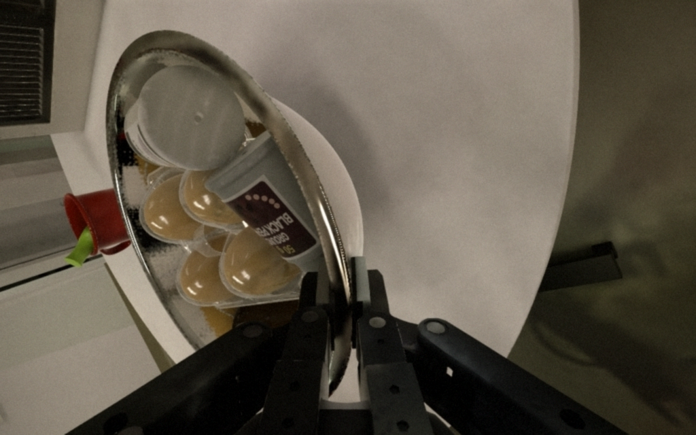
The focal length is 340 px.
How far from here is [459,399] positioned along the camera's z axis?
0.094 meters

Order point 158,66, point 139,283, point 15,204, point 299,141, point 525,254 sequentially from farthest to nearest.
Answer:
point 15,204 > point 139,283 > point 525,254 > point 158,66 > point 299,141

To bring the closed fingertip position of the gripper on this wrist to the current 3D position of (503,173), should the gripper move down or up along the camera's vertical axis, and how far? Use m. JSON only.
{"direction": "up", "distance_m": 0.050}

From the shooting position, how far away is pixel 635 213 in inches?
29.45

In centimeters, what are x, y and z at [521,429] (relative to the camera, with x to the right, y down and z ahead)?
(4.1, 5.0, 8.0)

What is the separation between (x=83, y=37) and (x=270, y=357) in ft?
1.709

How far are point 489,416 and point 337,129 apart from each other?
0.677ft

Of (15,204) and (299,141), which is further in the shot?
(15,204)

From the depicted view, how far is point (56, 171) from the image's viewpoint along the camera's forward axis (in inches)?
35.82

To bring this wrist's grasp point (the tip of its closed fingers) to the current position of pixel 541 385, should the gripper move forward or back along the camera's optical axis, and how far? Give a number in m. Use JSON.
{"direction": "back", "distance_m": 0.070}

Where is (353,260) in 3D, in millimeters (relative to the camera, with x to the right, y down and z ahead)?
(2, 19, 145)

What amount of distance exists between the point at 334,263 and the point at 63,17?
19.23 inches

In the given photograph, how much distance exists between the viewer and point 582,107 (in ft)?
2.453

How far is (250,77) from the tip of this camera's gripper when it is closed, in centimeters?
8.8

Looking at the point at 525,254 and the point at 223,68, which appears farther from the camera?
the point at 525,254

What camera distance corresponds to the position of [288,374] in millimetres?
83

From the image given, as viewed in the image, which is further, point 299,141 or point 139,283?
point 139,283

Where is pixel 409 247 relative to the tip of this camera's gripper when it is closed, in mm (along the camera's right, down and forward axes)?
(47, -4, 92)

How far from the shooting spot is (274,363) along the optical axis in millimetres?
102

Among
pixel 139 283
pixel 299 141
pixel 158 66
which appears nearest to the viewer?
pixel 299 141

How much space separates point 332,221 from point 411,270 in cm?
15.2

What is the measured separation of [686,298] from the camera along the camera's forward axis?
2.423ft

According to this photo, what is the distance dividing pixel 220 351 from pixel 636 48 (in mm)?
914

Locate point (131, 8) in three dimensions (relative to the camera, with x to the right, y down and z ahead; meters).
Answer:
(-0.236, -0.227, 0.367)

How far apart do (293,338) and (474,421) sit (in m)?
0.055

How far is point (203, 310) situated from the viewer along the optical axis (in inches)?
9.61

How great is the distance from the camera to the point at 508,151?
7.32 inches
